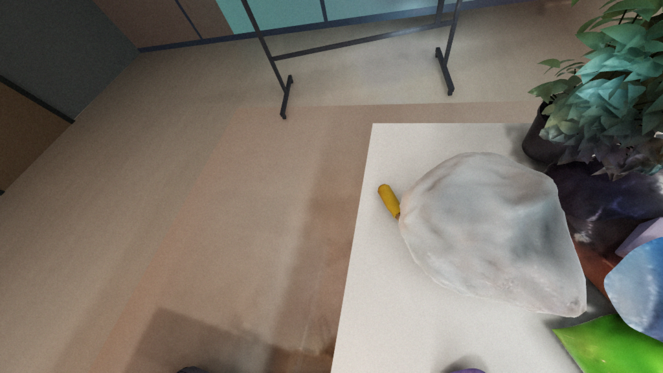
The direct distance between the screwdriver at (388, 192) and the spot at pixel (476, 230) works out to 19 cm.
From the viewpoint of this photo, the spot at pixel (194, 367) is 100 cm away.
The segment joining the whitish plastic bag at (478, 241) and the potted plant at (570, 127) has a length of 20 cm.
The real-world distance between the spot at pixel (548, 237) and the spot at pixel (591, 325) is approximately 15 cm.
